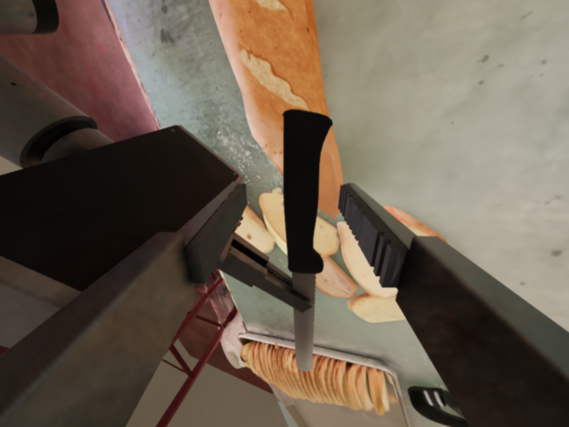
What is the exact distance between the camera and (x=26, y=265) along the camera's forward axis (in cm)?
6.5

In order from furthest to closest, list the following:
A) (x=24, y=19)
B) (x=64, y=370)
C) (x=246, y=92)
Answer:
(x=246, y=92) > (x=24, y=19) > (x=64, y=370)

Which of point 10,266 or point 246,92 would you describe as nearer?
point 10,266

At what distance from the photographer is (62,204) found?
80 mm

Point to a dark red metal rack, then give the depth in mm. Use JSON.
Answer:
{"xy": [198, 306], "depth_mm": 1661}

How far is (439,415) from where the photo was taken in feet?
1.445

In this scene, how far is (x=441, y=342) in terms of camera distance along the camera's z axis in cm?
3.8

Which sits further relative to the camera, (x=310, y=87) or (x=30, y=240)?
(x=310, y=87)

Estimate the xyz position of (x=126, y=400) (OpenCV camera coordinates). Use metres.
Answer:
(-0.024, 0.028, 0.033)

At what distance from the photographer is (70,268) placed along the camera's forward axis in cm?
7.1

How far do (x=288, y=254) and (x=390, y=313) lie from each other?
0.308 m

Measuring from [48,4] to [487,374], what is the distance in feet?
0.943

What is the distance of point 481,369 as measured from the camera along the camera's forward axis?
0.031 metres

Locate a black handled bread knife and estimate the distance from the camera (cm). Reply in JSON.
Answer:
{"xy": [302, 226], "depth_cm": 13.6}

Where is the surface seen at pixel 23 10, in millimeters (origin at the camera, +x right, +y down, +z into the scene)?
(-178, -140, 127)

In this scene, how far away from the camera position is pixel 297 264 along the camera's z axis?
15.6 cm

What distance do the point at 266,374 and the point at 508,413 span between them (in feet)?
2.311

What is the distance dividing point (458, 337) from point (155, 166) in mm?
156

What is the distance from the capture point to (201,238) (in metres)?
0.052
